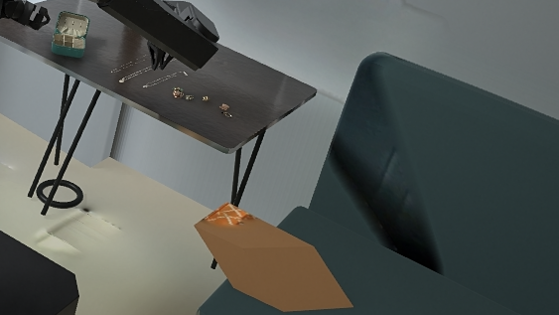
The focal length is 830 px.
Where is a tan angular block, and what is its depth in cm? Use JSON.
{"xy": [282, 261], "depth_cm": 221.6}
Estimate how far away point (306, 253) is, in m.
2.257
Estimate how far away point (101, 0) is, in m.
1.798
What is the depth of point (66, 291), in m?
2.184
